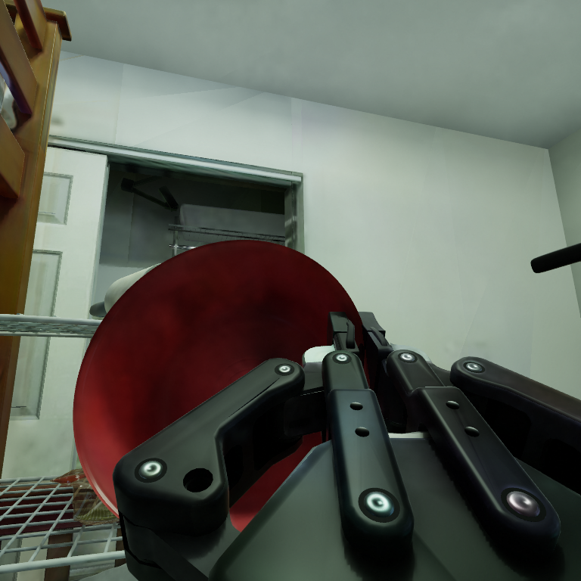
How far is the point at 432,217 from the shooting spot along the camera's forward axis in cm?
200.5

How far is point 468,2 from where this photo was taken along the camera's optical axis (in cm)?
147.3

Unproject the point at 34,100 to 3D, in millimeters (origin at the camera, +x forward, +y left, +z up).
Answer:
(767, 492, 366)

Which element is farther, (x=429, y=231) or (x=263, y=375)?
(x=429, y=231)

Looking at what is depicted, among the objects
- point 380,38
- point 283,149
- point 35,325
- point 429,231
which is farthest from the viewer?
point 429,231

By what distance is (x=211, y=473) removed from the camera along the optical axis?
0.080 metres

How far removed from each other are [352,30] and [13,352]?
161.7 centimetres

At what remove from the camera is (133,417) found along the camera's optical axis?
0.185m

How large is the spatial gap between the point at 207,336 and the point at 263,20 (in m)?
1.688

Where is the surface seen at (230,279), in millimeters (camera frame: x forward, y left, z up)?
(202, 31, 6)

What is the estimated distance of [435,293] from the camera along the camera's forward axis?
190.0cm

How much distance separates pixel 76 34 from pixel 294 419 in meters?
1.982

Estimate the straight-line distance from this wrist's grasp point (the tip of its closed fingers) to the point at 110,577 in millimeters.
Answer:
563

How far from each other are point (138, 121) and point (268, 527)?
187.5cm

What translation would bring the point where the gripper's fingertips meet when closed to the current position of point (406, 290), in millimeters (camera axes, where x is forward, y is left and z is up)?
(1686, -516, 16)

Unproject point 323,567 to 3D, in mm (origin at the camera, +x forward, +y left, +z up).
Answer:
(65, -5, -45)

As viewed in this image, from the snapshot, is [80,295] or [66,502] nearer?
[66,502]

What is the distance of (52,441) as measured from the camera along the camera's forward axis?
1322 millimetres

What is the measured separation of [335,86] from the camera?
6.125 feet

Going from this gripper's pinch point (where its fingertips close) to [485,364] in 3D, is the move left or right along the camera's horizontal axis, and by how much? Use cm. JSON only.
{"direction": "right", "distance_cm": 3.4}

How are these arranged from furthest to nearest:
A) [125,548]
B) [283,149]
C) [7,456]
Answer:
[283,149] > [7,456] > [125,548]

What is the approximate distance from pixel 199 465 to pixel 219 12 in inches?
70.54

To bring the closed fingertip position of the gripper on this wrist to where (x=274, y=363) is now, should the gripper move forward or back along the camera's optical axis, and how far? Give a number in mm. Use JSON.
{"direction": "back", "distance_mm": 50}

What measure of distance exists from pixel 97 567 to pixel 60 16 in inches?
67.44

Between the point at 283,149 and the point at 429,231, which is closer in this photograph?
the point at 283,149

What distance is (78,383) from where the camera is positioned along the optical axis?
163 millimetres

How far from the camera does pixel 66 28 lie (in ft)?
2.765
